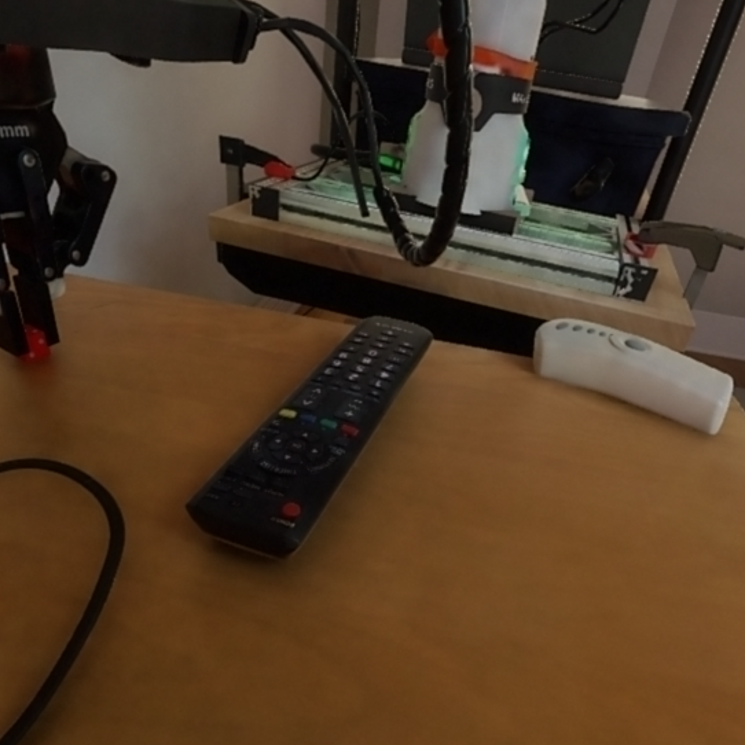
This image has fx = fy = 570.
front-most of the black remote control @ column 300, row 458, the white controller:
the black remote control
the white controller estimated length:
12.8 centimetres
